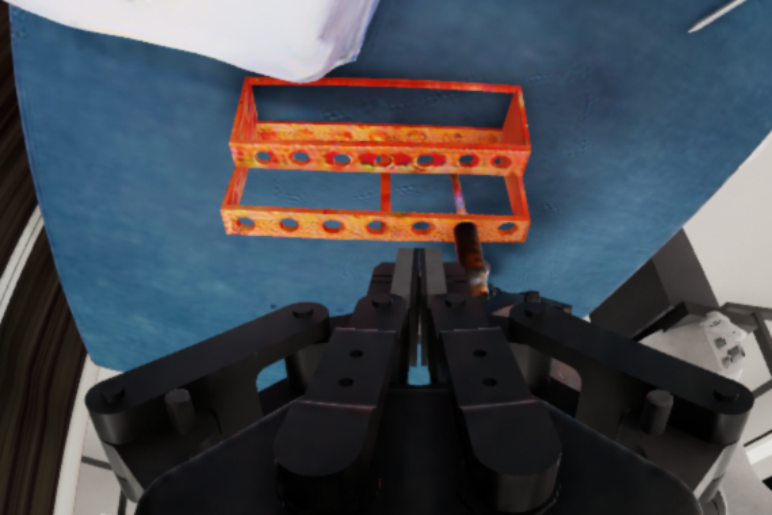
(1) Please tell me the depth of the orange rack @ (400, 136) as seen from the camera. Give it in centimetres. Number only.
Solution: 34.6
